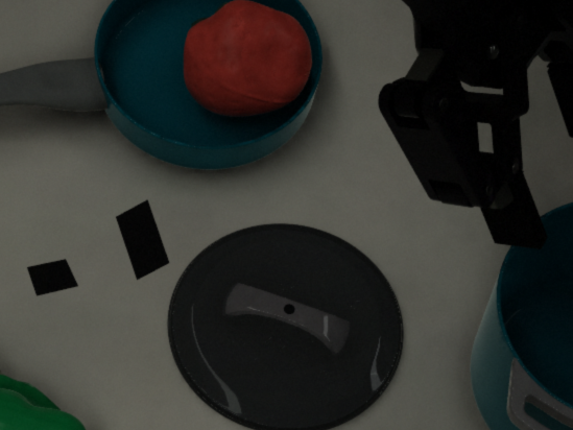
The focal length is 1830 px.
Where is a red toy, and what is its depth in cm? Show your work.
Pixel: (242, 58)
Edges: (183, 57), (312, 57)
Size in pixels = 312 - 183 = 129 px
Actual size ~ 6.3 cm
Distance = focal length * actual size / size in pixels = 1830 * 6.3 / 129 = 89.4 cm
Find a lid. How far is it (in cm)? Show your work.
Pixel: (262, 333)
Edges: (168, 317), (402, 340)
Size in pixels = sqrt((402 - 168)**2 + (340 - 317)**2) = 235 px
Actual size ~ 11.2 cm
Distance = focal length * actual size / size in pixels = 1830 * 11.2 / 235 = 87.2 cm
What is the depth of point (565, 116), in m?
0.773
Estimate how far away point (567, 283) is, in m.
0.884
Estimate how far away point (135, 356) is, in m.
0.867
